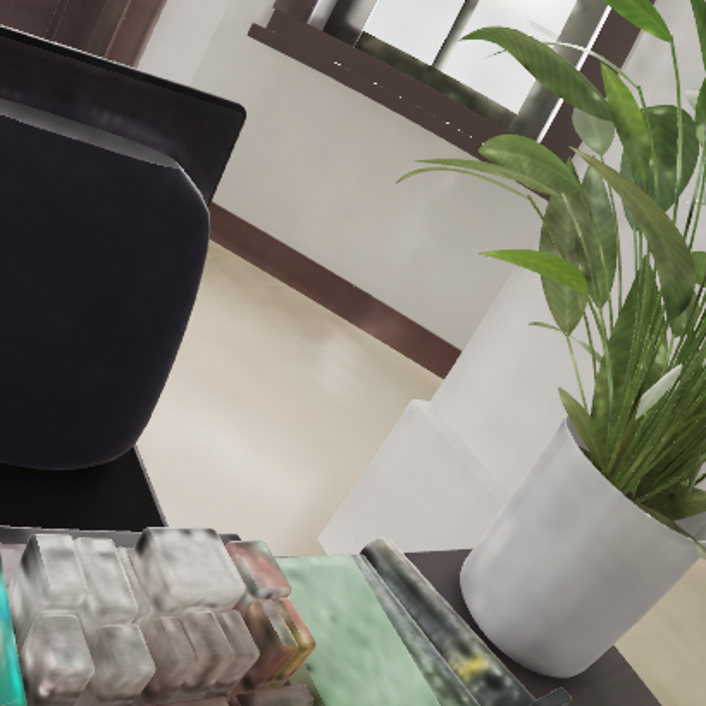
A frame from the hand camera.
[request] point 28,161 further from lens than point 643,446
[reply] yes
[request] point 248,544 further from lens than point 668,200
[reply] no
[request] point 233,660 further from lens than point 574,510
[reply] no
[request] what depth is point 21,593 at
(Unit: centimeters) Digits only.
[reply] 30.3
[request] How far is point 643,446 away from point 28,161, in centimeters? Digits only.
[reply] 58.9
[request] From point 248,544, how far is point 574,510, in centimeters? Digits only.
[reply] 24.3
